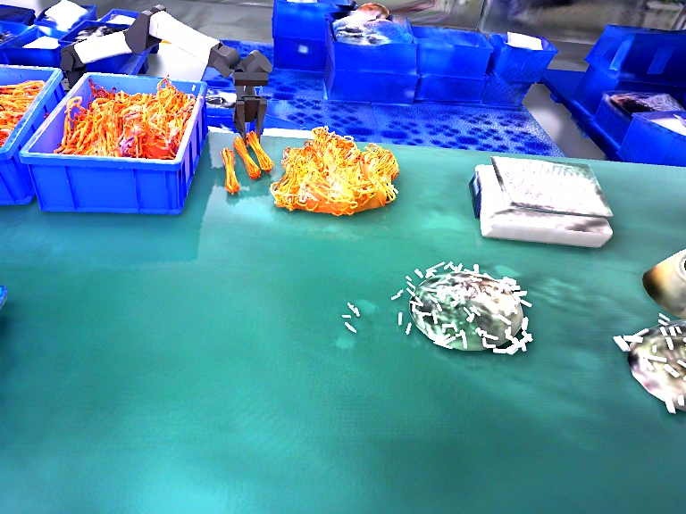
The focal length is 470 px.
i need the depth for the flat white box at (516, 201)
Reply in plain English. Its depth is about 1175 mm.
i need the depth for point (233, 277)
Reply in plain English. Its depth is about 968 mm.
i need the depth for point (537, 269)
Reply in plain English. Its depth is about 1100 mm.
i need the depth for point (67, 371)
Reply in plain English. Its depth is about 769 mm.
